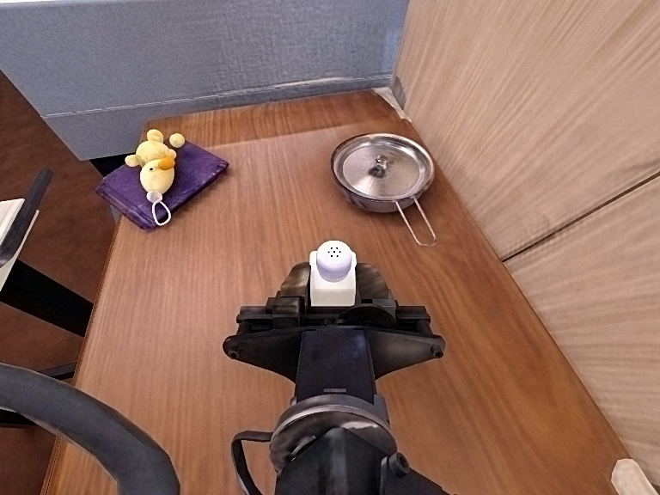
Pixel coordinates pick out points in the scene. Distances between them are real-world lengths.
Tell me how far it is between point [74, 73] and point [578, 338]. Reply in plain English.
Measured point to point, point [74, 73] and point [578, 338] are 56.4 centimeters apart.
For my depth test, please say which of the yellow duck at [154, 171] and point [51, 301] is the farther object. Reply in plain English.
For the yellow duck at [154, 171] versus point [51, 301], the deeper object is point [51, 301].
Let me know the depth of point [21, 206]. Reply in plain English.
The camera is separated from point [21, 206] by 28.9 centimeters.
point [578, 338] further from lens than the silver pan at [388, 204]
no
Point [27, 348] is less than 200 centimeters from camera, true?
yes
